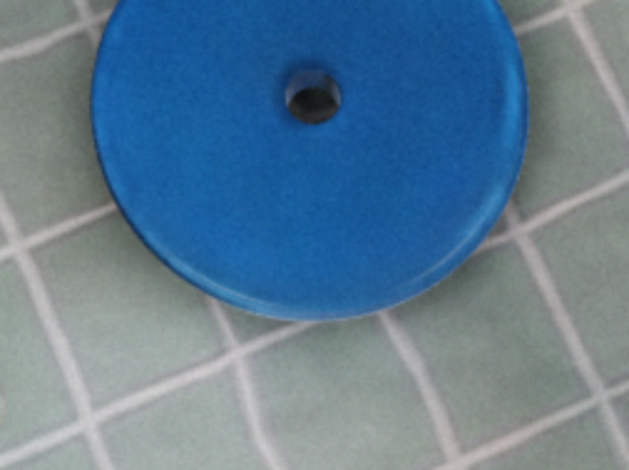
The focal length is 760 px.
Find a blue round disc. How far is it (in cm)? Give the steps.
Position in the image: (386, 155)
Edges: (91, 138), (527, 138)
Apparent size = 527 - 91 = 436 px
Physical size: about 10.5 cm
Distance = focal length * physical size / apparent size = 760 * 10.5 / 436 = 18.3 cm
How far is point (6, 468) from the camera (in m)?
0.187
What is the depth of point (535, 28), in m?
0.203
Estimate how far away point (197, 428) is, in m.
0.189
